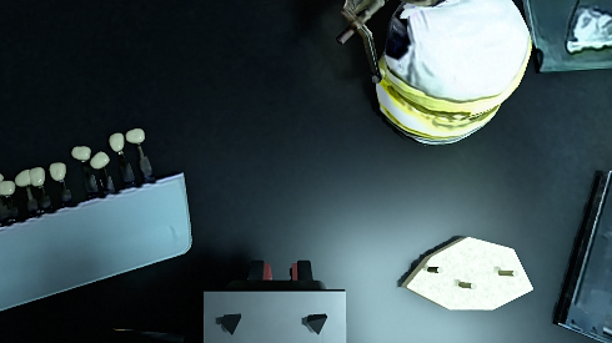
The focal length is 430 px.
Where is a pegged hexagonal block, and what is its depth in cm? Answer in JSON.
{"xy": [449, 267], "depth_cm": 22.0}
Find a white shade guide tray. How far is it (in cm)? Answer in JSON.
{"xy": [91, 231], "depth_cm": 22.8}
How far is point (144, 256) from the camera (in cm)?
22.5
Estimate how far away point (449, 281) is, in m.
0.22
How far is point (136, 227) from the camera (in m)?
0.23
